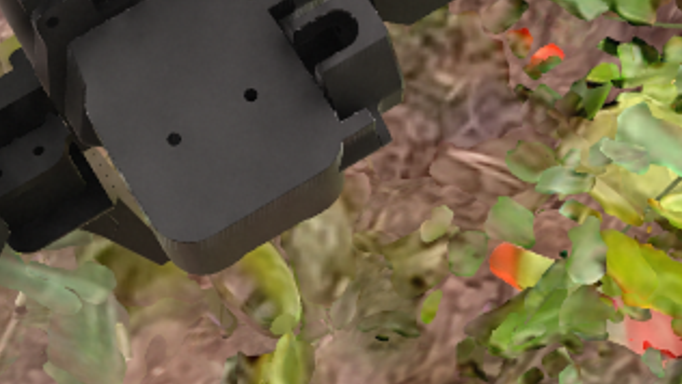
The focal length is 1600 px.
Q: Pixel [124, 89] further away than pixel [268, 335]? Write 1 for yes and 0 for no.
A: 0
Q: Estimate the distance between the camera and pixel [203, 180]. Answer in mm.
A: 357
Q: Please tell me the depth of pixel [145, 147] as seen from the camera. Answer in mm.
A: 359
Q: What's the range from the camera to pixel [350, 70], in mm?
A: 357
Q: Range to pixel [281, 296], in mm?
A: 499
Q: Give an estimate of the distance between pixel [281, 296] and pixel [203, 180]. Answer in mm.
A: 147
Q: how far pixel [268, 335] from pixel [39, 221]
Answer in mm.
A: 107
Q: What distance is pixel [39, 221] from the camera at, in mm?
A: 419
